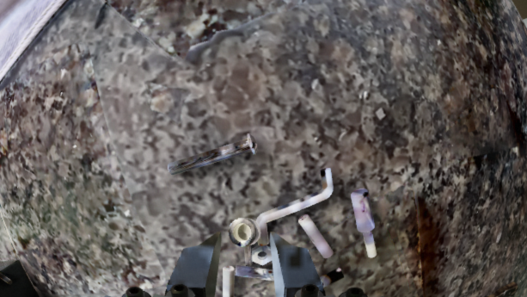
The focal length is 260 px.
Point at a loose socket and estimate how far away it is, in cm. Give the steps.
Location: (242, 232)
Edges: (228, 232), (260, 232)
Span in pixels = 260 - 228 = 32 px
Real span ≈ 1.7 cm
Depth = focal length · real span / span in pixels = 260 · 1.7 / 32 = 13.8 cm
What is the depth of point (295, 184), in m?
0.145
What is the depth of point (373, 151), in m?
0.145
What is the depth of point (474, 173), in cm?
14.6
